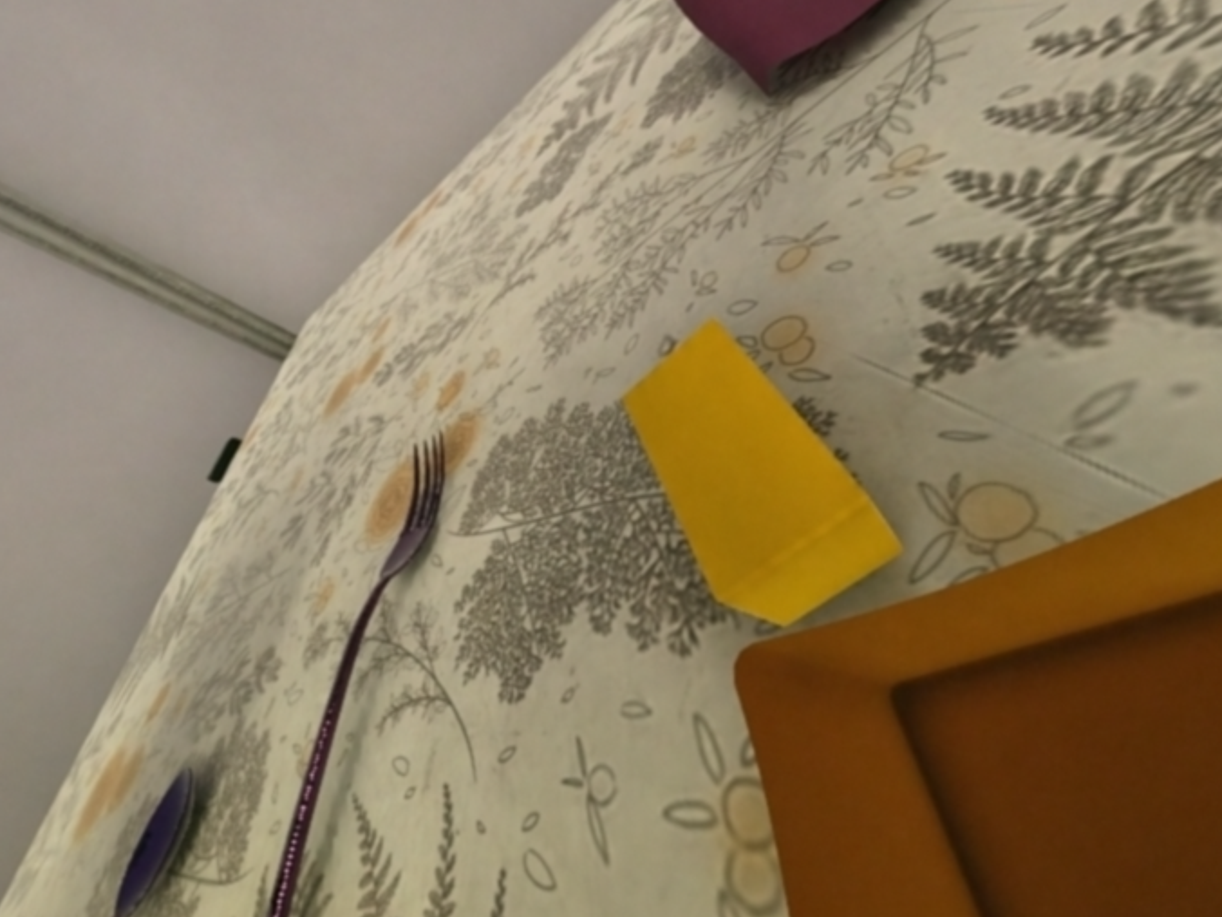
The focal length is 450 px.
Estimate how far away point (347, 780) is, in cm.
13.5
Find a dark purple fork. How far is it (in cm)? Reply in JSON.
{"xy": [407, 539], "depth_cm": 17.1}
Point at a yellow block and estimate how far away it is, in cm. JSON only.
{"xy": [738, 525], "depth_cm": 6.6}
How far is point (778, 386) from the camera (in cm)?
10.4
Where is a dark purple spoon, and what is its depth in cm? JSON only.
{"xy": [143, 858], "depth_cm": 18.2}
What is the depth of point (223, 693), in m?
0.219
